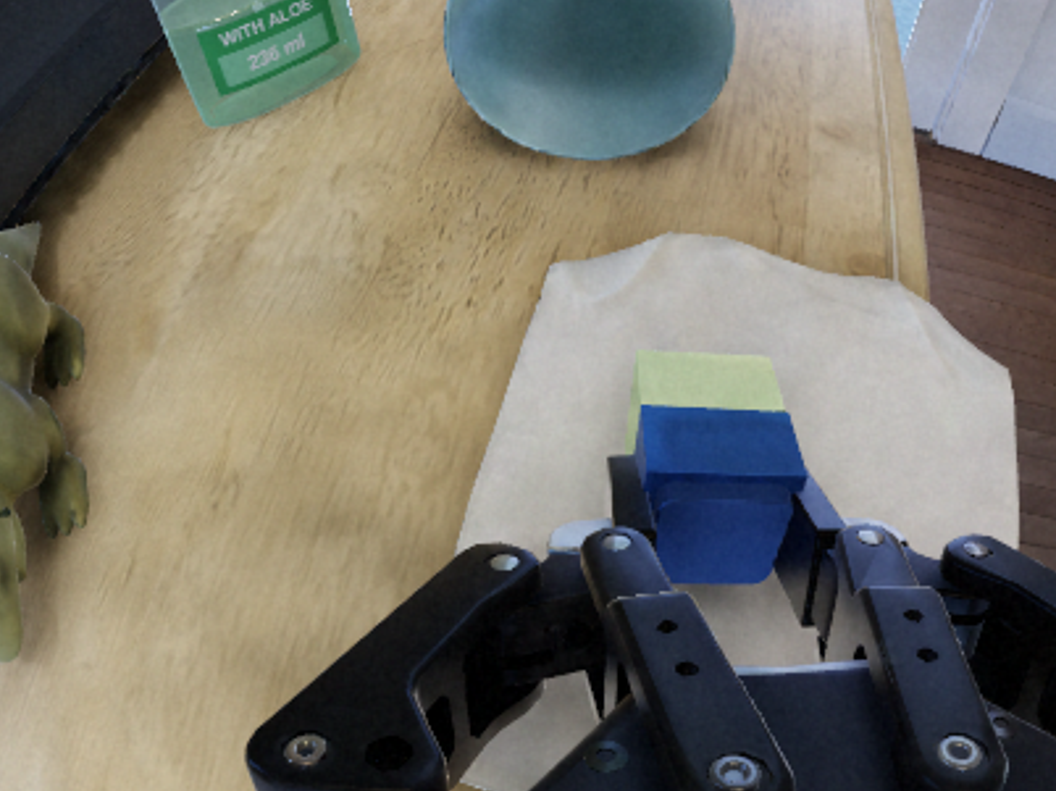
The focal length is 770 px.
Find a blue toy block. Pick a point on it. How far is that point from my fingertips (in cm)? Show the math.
Where the fingertips would meet: at (701, 492), depth ≈ 17.1 cm
Blue toy block: at (721, 458), depth ≈ 14.6 cm
Forward = object depth − fingertip depth = 14.6 − 17.1 = -2.5 cm
Right of the fingertips ≈ 0.0 cm
Down from the fingertips ≈ -0.8 cm
Straight-line distance = √(forward² + right² + down²) = √((-2.5)² + 0.0² + (-0.8)²) = 2.6 cm
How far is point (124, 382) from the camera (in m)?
0.21
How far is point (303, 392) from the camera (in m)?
0.20
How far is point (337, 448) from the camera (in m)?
0.20
